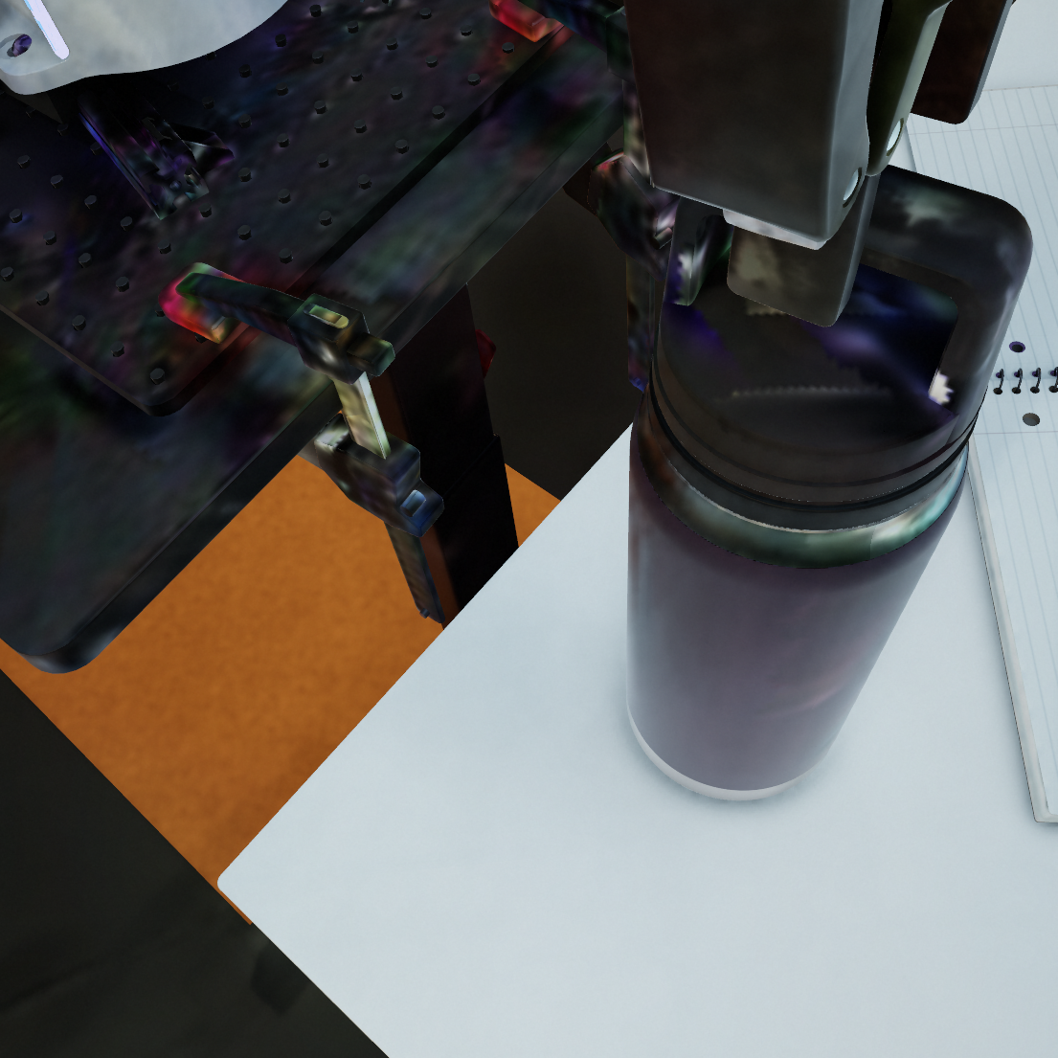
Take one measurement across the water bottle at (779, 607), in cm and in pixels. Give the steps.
Actual span: about 7.7 cm
Edges: (627, 579), (893, 629)
Span in the image = sqrt((893 - 627)^2 + (629 - 579)^2) = 271 px
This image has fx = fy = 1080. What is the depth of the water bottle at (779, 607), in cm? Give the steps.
Depth = focal length * actual span / span in the image = 1080 * 7.7 / 271 = 30.7 cm
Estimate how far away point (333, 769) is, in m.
0.464
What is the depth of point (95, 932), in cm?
118.1
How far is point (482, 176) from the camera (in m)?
0.477
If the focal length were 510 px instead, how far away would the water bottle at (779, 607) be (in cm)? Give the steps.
Depth = focal length * actual span / span in the image = 510 * 7.7 / 271 = 14.5 cm
